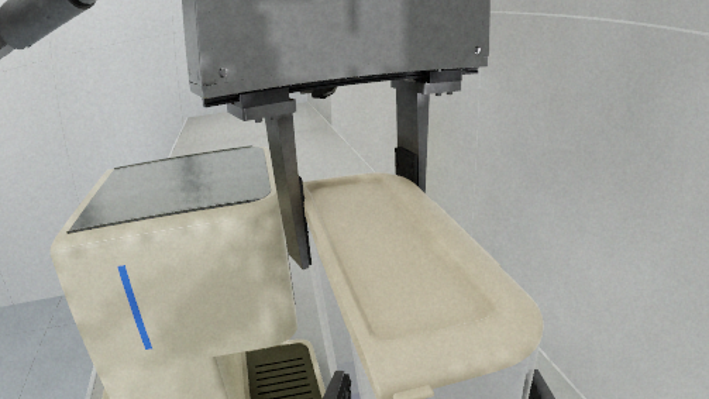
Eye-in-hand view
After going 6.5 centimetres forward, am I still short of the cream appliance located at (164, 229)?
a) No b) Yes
b
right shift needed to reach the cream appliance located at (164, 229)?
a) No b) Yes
a
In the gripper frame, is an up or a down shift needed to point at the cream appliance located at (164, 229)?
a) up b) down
a
